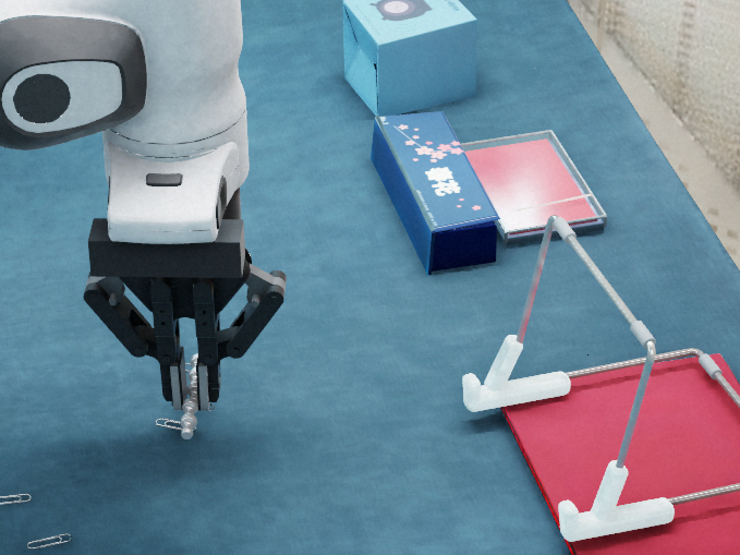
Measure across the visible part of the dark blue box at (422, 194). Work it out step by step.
Actual size ≈ 6.6 cm
Edges: (395, 208), (473, 170)
Apparent size = sqrt((473 - 395)^2 + (208 - 170)^2) = 87 px
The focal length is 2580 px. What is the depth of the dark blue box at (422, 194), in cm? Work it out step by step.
Distance from the camera = focal length * actual size / apparent size = 2580 * 6.6 / 87 = 195.7 cm
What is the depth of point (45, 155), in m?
1.992
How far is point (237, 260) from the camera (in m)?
1.521
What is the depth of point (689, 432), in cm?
166.2
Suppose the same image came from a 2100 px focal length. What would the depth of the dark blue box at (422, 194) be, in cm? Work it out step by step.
Distance from the camera = focal length * actual size / apparent size = 2100 * 6.6 / 87 = 159.3 cm
